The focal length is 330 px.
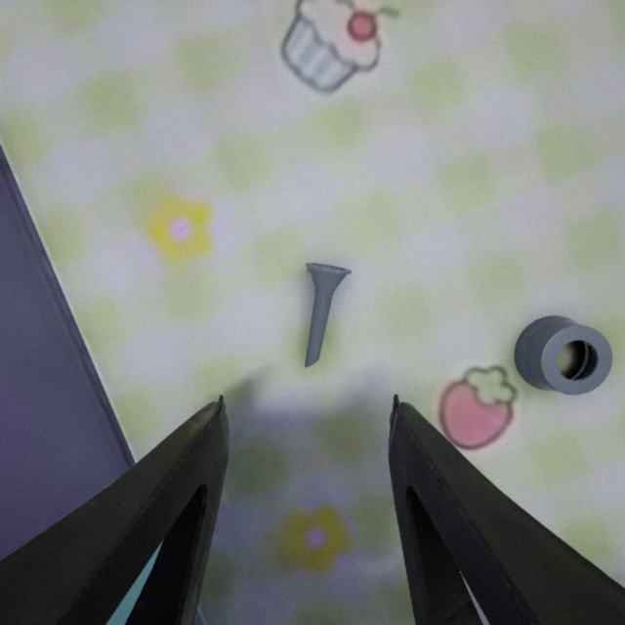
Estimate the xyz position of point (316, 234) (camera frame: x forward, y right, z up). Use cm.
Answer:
(15.2, 0.2, 3.6)

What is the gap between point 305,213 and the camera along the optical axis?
151 mm

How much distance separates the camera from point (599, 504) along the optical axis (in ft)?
0.529

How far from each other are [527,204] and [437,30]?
8.7cm

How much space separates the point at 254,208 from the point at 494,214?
11.1 centimetres

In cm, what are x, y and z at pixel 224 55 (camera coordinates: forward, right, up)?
(14.6, -4.0, 11.5)

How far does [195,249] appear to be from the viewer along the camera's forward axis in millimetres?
153

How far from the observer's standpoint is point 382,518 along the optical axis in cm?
16.3

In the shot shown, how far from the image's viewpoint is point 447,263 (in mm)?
152

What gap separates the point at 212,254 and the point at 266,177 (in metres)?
0.044

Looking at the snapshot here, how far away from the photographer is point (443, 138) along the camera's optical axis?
0.148m

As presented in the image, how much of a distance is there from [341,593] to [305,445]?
80 mm

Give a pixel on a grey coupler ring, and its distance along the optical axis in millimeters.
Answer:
(545, 348), 140 millimeters

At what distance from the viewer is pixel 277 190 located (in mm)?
151

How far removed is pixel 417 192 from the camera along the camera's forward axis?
0.492 feet
